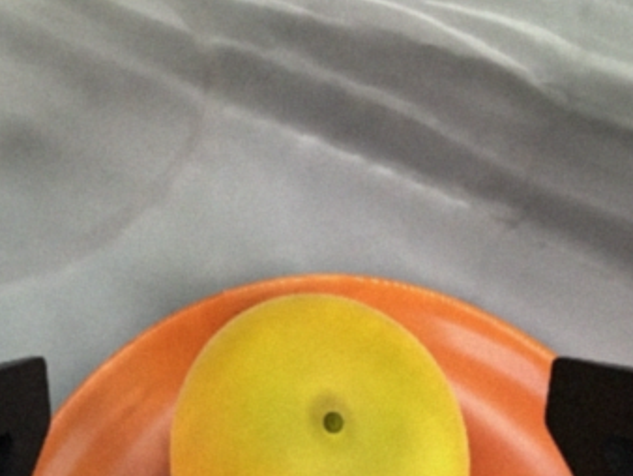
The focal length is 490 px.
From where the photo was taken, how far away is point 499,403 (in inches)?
6.73

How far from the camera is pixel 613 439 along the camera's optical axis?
3.43 inches

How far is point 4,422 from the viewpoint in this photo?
71 mm

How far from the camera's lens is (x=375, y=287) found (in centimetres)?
17.4

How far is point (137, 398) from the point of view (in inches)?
5.99

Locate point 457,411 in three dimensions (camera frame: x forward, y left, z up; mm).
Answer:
(125, -32, -41)

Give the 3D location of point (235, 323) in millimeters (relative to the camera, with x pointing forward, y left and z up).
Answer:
(128, 22, -22)

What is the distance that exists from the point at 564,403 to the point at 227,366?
6.7 cm

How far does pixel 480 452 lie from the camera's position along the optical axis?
16.6 cm

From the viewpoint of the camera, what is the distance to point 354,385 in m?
0.112

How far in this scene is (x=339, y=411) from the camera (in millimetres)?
109

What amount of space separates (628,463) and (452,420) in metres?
0.038

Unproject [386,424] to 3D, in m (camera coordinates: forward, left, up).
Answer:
(0.109, -0.014, -0.039)

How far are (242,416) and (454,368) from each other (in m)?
0.090

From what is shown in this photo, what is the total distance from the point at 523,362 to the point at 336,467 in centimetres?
9.1

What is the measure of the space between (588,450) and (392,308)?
8.8cm

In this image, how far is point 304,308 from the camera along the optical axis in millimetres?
126
